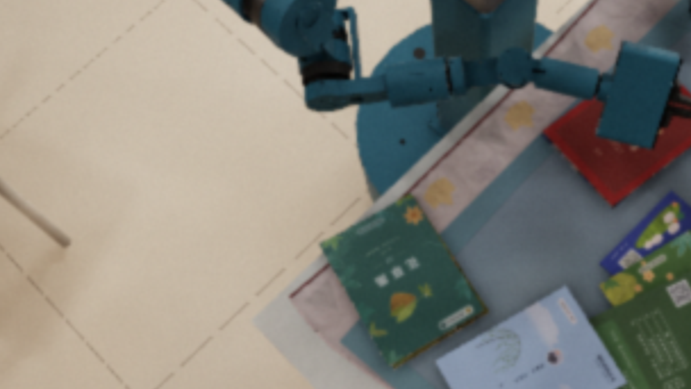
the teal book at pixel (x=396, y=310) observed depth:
4.9 ft
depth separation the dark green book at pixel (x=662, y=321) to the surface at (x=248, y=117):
3.6 ft
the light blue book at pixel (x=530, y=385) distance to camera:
4.7 ft
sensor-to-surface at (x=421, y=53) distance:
7.3 ft
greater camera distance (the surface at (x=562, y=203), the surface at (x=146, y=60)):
the surface at (x=146, y=60)
